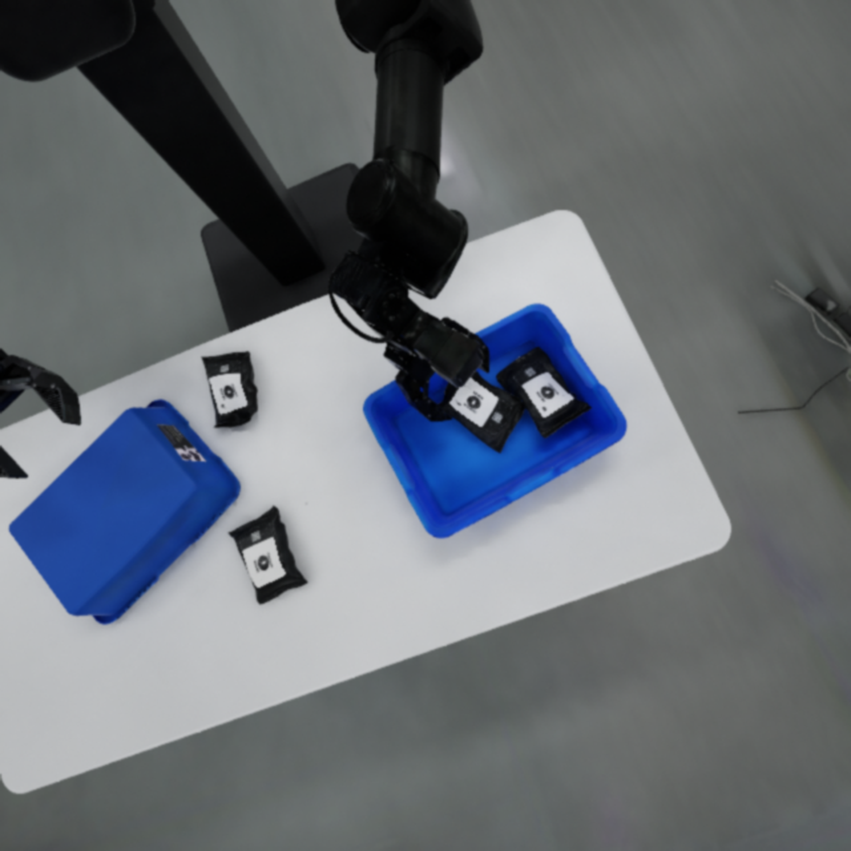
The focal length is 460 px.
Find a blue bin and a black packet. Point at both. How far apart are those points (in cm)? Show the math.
Blue bin: pixel (129, 501), depth ≈ 70.1 cm
Black packet: pixel (269, 533), depth ≈ 71.6 cm
Offset in the image plane ≈ 21.5 cm
Depth offset = 71.6 − 70.1 = 1.5 cm
Distance = √(offset in the image plane² + depth offset²) = √(21.5² + 1.5²) = 21.6 cm
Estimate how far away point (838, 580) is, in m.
1.297
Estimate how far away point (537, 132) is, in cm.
168.5
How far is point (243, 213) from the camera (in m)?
1.071
